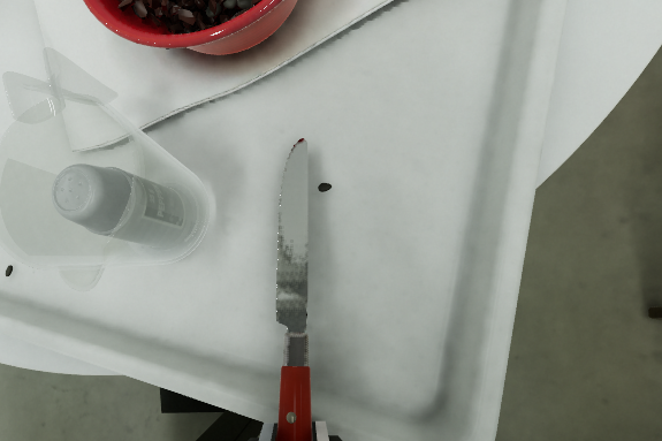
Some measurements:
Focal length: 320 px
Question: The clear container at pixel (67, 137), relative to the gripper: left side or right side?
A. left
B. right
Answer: A. left

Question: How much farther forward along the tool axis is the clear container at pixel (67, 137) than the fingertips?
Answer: 2.0 centimeters

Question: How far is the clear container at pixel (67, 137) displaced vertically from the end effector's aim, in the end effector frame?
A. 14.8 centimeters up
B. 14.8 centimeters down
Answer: A. 14.8 centimeters up

